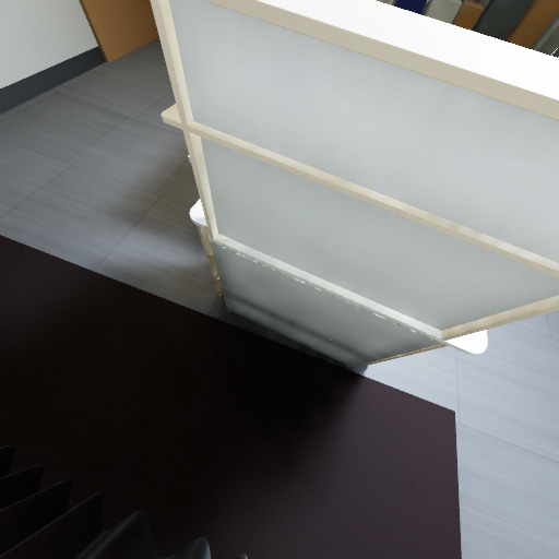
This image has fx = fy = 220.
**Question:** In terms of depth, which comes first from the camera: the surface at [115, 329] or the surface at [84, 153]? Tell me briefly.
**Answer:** The surface at [115, 329] is in front.

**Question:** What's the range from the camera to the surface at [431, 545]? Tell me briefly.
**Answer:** Looks like 754 millimeters.

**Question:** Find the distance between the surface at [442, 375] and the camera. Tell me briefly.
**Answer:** Somewhere near 1036 millimeters.

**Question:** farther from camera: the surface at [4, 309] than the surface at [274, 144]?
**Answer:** yes

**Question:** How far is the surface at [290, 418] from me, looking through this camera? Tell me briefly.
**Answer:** Its depth is about 874 millimeters.

